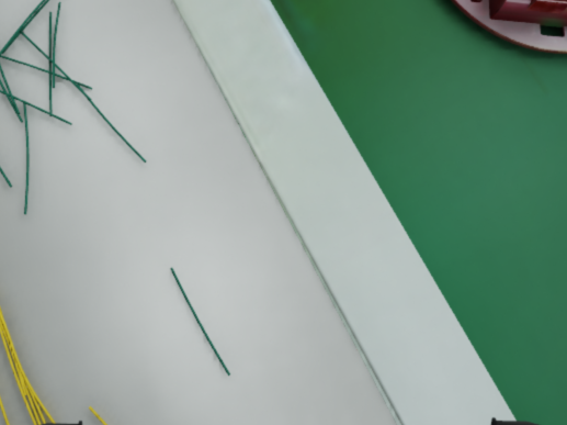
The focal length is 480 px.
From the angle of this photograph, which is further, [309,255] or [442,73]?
[442,73]

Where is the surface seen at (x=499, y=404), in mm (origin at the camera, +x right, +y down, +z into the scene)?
(80, 70, 188)

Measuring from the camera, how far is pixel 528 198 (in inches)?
8.14

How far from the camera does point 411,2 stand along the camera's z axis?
0.22 metres

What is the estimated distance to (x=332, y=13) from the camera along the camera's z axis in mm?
211

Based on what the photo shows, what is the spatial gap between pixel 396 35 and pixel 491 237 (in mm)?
96

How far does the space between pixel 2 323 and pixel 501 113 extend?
0.709ft

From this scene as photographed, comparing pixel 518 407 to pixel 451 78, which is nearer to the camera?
pixel 518 407

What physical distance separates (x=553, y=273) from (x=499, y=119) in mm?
68

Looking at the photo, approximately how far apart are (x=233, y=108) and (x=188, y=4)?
0.05m

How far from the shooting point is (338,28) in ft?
0.69

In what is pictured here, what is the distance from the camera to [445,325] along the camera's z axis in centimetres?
19.0

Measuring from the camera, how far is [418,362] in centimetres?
18.6

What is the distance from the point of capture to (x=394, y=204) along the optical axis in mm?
199

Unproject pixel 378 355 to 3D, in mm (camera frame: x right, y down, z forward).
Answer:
(35, 52, 185)

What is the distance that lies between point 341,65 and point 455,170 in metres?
0.07

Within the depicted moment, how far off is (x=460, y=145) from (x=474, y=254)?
1.81 inches

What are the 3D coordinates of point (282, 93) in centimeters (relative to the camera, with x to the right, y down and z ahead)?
(-0.1, -5.0, 19.8)

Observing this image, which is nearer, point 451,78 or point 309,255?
point 309,255

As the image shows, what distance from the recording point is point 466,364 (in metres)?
0.19

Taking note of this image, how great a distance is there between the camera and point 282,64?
7.89 inches
